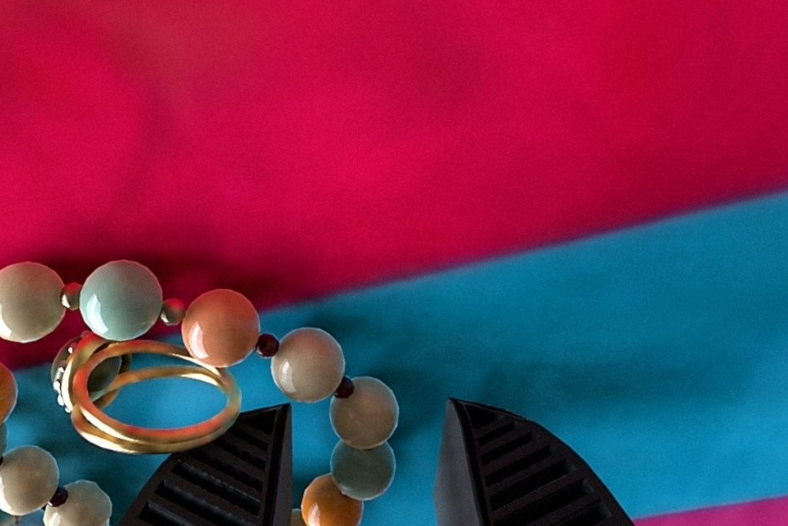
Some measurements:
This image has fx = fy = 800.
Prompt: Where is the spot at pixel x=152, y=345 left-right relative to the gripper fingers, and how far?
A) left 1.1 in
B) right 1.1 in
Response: A

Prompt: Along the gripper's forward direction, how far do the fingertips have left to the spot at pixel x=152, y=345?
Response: 0.2 in.

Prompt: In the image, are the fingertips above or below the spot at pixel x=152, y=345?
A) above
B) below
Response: B

